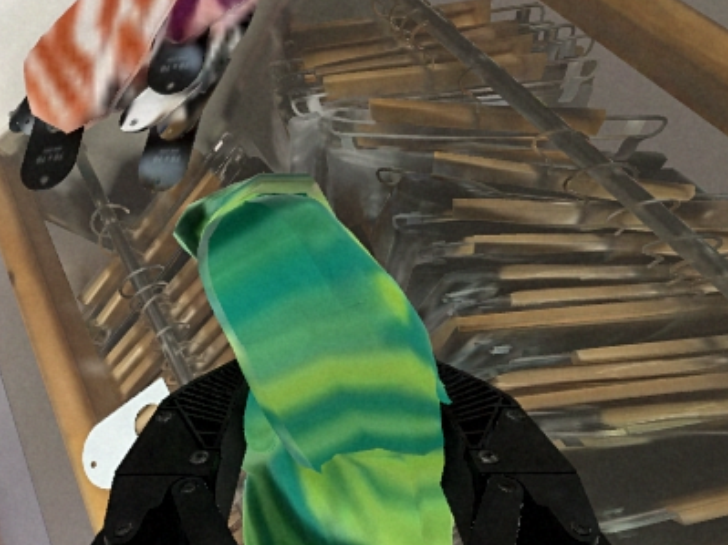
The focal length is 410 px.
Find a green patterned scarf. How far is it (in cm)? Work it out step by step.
Position in the image: (281, 307)
Endpoints: (244, 411), (437, 368)
Size in the image = √((437 - 244)² + (411 - 368)²) = 198 px
True size ≈ 6.7 cm
Depth = focal length × true size / size in the image = 410 × 6.7 / 198 = 13.9 cm
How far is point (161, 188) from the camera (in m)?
0.350
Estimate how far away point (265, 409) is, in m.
0.136
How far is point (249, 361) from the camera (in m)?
0.130
